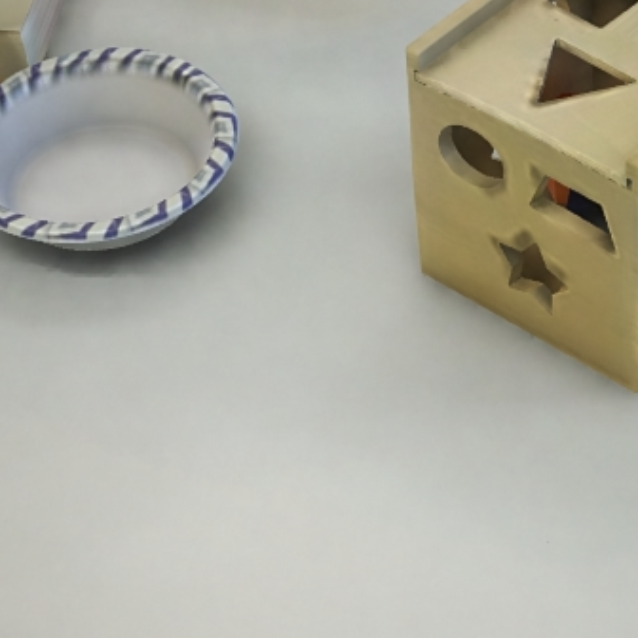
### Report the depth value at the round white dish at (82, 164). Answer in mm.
1326 millimeters

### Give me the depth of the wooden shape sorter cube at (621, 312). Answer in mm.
1141 millimeters

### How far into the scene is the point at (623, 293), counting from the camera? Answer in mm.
1131 millimeters

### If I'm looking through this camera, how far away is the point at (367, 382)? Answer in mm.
1191 millimeters

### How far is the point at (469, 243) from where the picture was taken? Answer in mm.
1198 millimeters

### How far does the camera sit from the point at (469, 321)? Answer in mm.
1215 millimeters

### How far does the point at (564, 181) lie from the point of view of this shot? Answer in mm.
1118 millimeters

